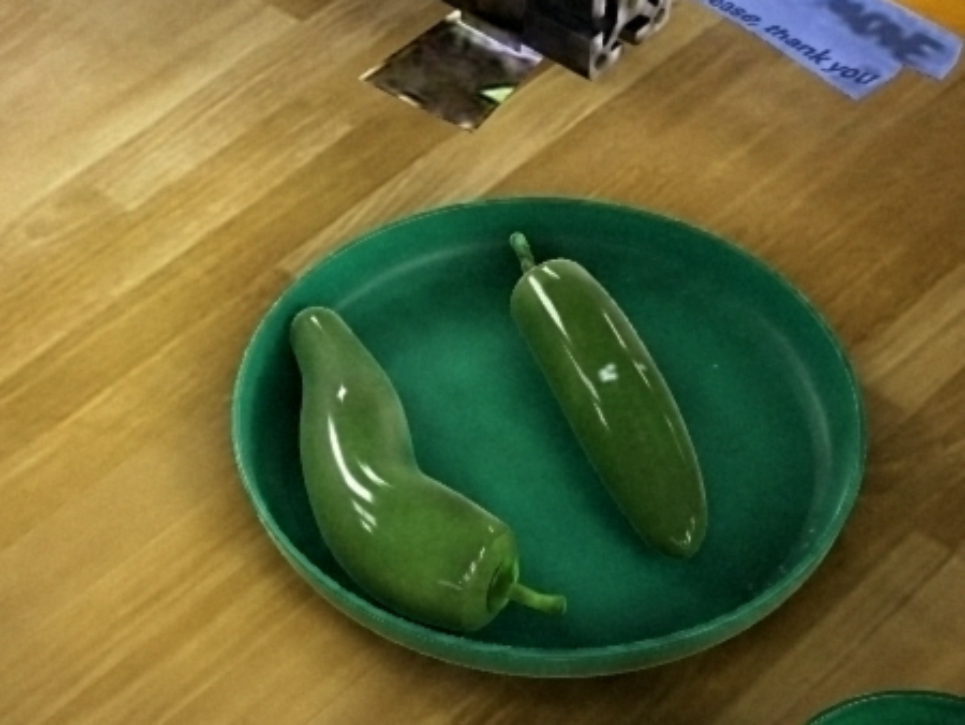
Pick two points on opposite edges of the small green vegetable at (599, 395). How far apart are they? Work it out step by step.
Physical span ≈ 3.0 cm
Opposite edges: (564, 415), (655, 366)
Apparent span = √((655 − 564)² + (415 − 366)²) = 103 px
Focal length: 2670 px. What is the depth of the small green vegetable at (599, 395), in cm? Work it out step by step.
Depth = focal length × physical span ÷ apparent span = 2670 × 3.0 ÷ 103 = 77.8 cm
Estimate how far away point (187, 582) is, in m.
0.769
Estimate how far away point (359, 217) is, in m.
0.875
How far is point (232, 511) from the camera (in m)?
0.787
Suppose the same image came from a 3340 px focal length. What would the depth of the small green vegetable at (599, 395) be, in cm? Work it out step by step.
Depth = focal length × physical span ÷ apparent span = 3340 × 3.0 ÷ 103 = 97.3 cm
